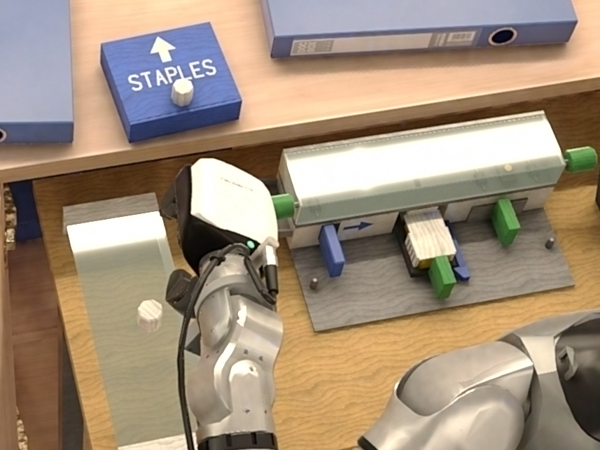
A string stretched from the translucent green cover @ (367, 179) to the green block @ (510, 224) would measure 0.16 m.
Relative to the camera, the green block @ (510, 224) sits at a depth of 1.48 m.
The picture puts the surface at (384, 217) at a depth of 1.47 m.
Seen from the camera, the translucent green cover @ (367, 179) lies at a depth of 1.43 m.
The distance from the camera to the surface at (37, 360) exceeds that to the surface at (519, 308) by 0.69 m.
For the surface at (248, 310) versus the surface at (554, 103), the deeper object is the surface at (554, 103).
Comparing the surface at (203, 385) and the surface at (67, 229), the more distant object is the surface at (67, 229).
